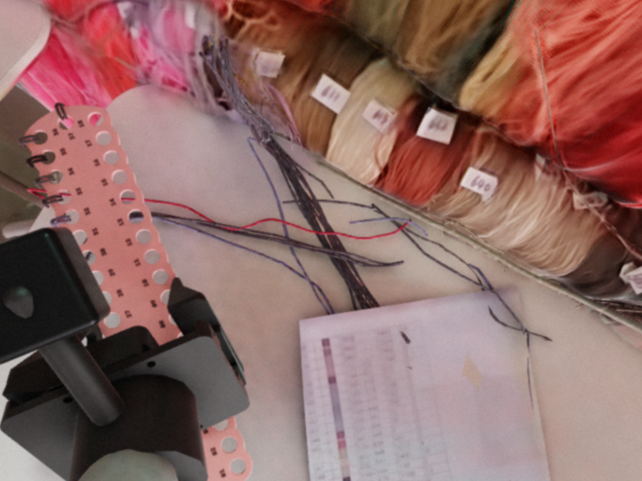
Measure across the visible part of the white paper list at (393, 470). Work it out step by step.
Actual size ≈ 20.6 cm
Edge pixels: (309, 477), (547, 459)
Size in the image = sqrt((547 - 309)^2 + (477 - 459)^2) = 239 px
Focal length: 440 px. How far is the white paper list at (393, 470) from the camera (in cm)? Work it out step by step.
Depth = focal length * actual size / size in the image = 440 * 20.6 / 239 = 37.9 cm
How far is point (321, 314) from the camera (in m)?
0.380
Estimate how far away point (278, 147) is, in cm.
39.5
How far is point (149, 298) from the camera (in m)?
0.307
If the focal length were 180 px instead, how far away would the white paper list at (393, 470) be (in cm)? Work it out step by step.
Depth = focal length * actual size / size in the image = 180 * 20.6 / 239 = 15.5 cm
